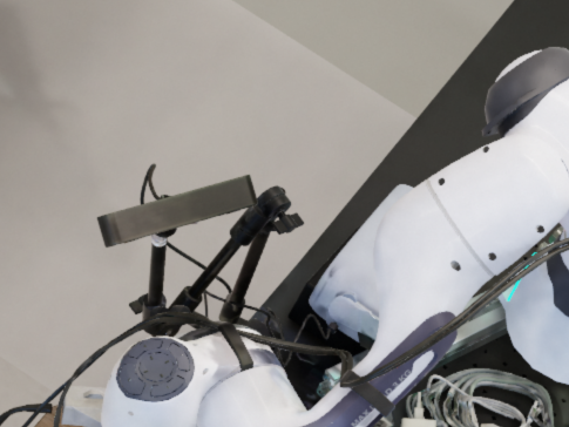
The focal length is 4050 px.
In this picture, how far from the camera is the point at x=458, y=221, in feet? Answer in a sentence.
The point at x=458, y=221 sits 12.2ft from the camera.
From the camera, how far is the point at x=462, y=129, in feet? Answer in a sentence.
The picture puts the point at x=462, y=129 at a depth of 15.2ft.
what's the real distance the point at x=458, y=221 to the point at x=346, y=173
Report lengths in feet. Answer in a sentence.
Measured in 3D, the distance from the point at x=458, y=221 to the point at x=346, y=173 is 6.0ft.
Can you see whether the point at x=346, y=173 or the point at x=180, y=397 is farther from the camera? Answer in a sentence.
When the point at x=346, y=173 and the point at x=180, y=397 are compared by camera distance, the farther is the point at x=346, y=173.
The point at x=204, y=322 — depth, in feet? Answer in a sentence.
Looking through the camera, the point at x=204, y=322 is about 12.4ft away.
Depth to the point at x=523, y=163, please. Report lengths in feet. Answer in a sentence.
The z-distance from the camera to the point at x=523, y=163 is 12.2ft.
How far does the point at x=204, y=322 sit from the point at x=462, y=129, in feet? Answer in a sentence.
The point at x=462, y=129 and the point at x=204, y=322 are 3.0ft apart.
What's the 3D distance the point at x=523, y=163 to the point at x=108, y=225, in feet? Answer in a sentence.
As the crow flies, the point at x=523, y=163 to the point at x=108, y=225 is 1.6ft.
